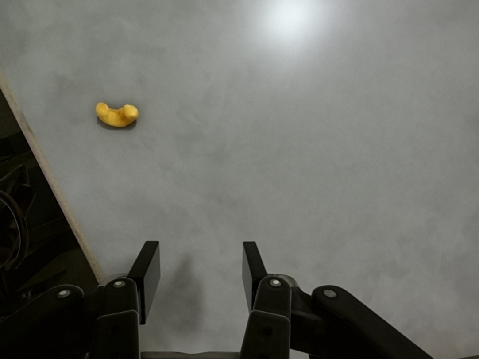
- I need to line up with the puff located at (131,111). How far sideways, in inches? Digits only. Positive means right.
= -2.5
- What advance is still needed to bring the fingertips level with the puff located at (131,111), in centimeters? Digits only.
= 10.1
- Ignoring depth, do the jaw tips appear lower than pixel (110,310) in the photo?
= no
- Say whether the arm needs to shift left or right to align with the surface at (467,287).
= right
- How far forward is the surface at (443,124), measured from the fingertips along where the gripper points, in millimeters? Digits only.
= 131
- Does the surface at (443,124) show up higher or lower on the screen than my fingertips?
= higher
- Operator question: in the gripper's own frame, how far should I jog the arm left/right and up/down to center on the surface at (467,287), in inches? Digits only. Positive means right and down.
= [11.0, 4.1]
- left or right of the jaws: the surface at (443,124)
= right
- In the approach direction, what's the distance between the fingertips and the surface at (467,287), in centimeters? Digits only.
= 12.7
